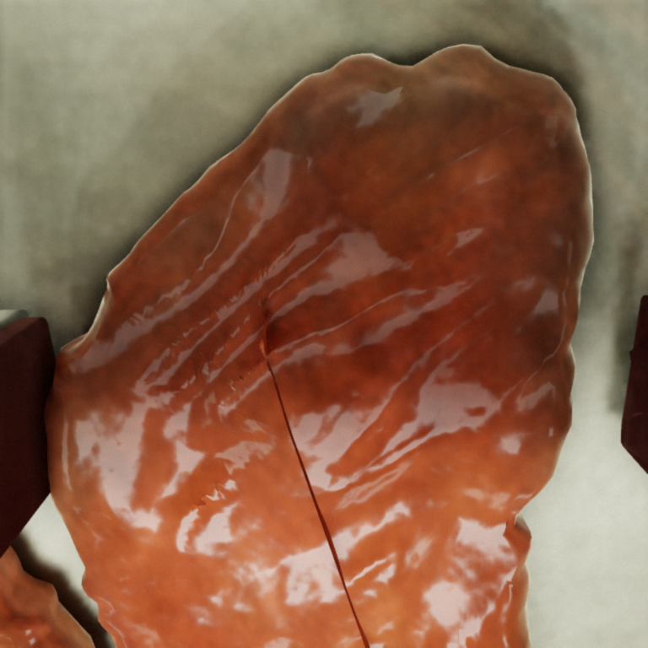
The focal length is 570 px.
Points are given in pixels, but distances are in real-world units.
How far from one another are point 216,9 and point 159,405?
0.162ft

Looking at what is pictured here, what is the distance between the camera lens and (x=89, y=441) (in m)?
0.070

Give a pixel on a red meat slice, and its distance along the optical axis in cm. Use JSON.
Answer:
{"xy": [380, 457], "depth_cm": 7.1}

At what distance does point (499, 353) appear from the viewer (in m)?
0.067

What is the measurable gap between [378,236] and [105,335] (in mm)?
34

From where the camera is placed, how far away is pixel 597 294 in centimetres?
7.9

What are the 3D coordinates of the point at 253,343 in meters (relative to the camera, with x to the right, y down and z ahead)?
(-0.008, 0.002, 0.069)

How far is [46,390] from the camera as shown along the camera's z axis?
0.073m

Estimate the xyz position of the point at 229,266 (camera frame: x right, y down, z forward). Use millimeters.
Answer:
(-11, -7, 67)

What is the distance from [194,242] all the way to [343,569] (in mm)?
45

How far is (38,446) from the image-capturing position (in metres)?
0.070

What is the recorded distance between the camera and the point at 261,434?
70 mm

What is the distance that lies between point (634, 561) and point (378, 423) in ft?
0.173

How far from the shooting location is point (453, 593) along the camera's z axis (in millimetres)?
74

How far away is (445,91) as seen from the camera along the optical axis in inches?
2.43
